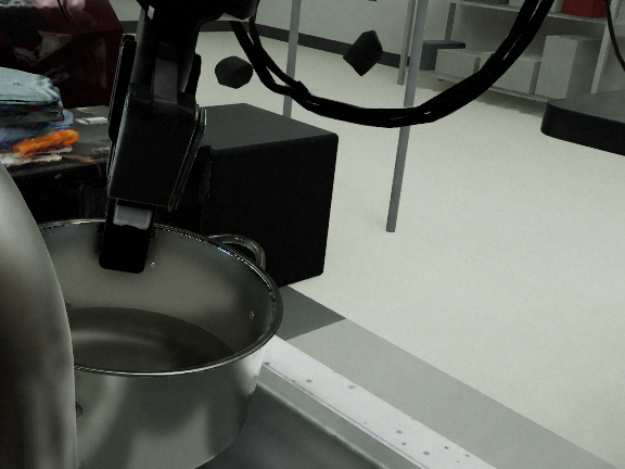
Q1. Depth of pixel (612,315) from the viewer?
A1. 1.91 meters

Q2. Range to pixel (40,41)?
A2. 1.80 meters

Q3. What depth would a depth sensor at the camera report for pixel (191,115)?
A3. 0.30 meters

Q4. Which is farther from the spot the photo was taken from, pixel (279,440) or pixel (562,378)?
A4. Pixel (562,378)

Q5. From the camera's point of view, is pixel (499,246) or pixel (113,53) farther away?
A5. Pixel (499,246)

